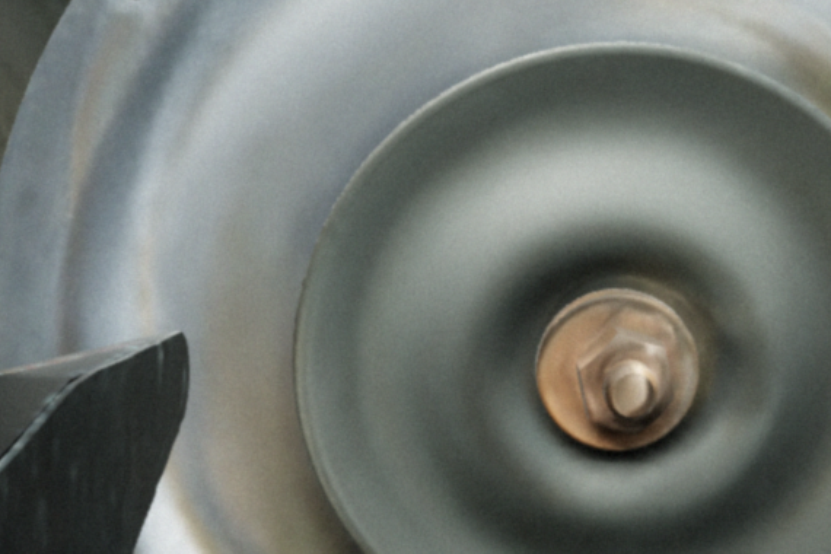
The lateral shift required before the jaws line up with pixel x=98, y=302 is 5.6cm to the left.
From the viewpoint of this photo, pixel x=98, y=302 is 14.1cm away.
